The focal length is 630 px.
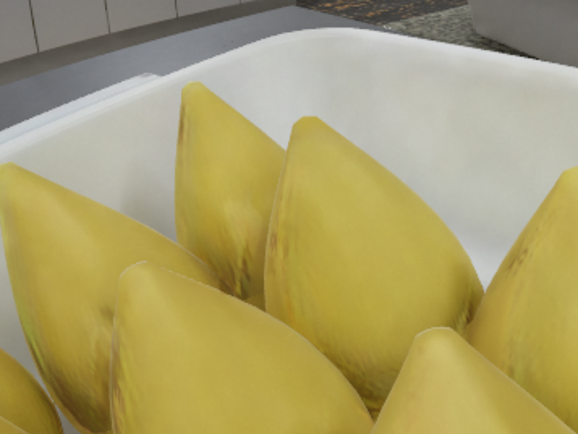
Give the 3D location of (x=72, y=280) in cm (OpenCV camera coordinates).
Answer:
(-5.3, 1.6, 14.8)

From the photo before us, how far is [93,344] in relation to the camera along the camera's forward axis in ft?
0.481

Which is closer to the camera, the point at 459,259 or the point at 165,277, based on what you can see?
the point at 165,277

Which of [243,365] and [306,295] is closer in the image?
[243,365]

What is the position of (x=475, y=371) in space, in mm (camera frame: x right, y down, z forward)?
(27, 23, 88)

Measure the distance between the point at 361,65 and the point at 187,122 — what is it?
0.099 meters

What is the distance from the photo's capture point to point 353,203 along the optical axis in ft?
0.478

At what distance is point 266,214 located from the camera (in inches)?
7.22

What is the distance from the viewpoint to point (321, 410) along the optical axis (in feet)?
0.385

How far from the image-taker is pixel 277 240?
154mm

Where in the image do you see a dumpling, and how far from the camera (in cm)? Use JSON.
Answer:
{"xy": [188, 394], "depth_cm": 10.7}

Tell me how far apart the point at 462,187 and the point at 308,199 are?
0.116 m

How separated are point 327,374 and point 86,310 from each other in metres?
0.061

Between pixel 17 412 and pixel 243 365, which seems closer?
pixel 243 365

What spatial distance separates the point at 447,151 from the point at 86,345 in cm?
16.0

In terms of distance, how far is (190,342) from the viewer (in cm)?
10.9

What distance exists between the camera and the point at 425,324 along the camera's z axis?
0.142 meters

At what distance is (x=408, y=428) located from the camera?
0.288 feet
